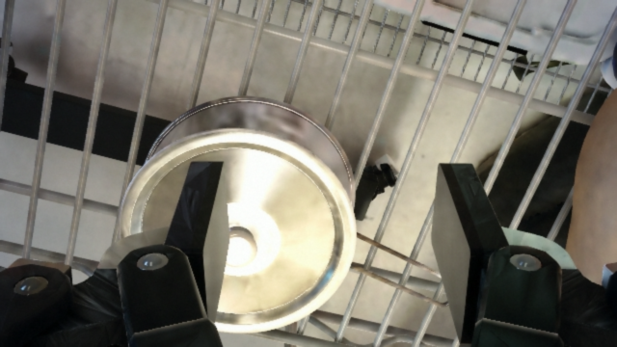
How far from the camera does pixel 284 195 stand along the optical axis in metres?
0.28

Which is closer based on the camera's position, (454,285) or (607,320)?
(607,320)

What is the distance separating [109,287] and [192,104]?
0.622ft

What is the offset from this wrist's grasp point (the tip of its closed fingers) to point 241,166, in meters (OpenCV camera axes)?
(-0.032, -0.008, 0.115)

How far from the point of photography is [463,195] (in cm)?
14.2

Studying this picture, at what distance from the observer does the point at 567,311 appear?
11.4cm

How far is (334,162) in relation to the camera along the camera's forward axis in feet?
0.98

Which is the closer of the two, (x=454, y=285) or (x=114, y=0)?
(x=454, y=285)

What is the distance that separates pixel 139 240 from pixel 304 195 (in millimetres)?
156

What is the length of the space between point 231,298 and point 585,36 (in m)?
0.57

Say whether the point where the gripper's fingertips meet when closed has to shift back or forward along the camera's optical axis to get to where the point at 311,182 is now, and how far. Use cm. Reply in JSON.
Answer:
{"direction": "forward", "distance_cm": 12.0}

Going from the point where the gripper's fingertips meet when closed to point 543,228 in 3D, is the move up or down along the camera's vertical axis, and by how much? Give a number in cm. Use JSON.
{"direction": "down", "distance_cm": 7.7}

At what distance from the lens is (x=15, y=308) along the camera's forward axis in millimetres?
105

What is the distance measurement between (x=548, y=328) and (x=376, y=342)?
0.27 meters

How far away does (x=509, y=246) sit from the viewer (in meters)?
0.12

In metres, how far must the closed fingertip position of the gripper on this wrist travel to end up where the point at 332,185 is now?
0.12

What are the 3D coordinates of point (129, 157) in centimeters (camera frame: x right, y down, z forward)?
(-8.0, -0.7, 31.3)

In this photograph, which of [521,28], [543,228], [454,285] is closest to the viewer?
[454,285]

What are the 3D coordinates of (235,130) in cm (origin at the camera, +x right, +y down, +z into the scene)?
(-2.8, -1.7, 27.1)

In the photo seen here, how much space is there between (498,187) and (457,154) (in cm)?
76.9

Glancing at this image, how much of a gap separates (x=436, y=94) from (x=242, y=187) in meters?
0.09

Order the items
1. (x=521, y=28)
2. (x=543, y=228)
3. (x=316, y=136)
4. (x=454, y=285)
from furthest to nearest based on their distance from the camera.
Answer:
(x=543, y=228) → (x=521, y=28) → (x=316, y=136) → (x=454, y=285)

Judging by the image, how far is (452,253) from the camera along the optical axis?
0.14m

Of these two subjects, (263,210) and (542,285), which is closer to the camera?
(542,285)

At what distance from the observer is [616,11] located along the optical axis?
0.29 metres

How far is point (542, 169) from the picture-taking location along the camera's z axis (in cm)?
31.9

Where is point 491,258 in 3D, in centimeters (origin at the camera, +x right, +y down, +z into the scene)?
(3.1, 1.4, 11.8)
